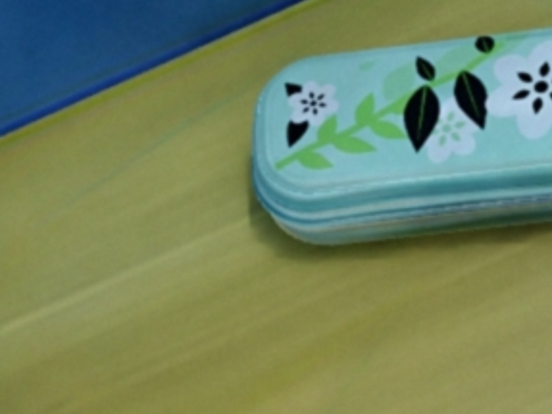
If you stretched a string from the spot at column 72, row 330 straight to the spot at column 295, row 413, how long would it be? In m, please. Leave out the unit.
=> 0.107
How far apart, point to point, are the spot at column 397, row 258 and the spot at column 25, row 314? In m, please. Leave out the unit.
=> 0.159
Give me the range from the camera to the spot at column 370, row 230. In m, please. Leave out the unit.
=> 1.153
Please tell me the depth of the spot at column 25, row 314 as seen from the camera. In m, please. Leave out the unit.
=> 1.185
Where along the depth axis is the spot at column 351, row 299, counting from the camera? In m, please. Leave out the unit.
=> 1.153
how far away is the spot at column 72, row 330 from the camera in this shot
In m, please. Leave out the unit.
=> 1.177
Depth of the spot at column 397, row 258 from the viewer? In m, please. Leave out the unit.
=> 1.157
